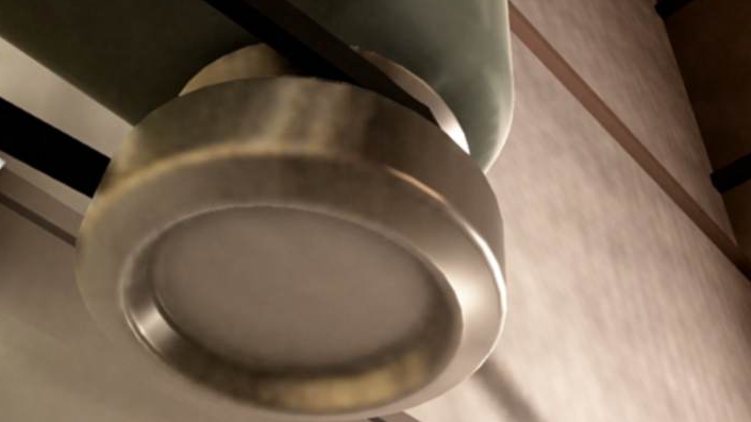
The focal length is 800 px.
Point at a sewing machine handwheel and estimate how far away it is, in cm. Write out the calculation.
Location: (369, 273)
Edges: (79, 227), (504, 237)
Apparent size = √((504 - 79)² + (237 - 227)²) = 425 px
True size ≈ 7.5 cm
Distance from the camera = focal length × true size / apparent size = 800 × 7.5 / 425 = 14.1 cm
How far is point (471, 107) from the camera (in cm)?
18.8
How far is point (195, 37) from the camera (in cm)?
17.8
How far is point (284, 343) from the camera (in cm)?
17.2
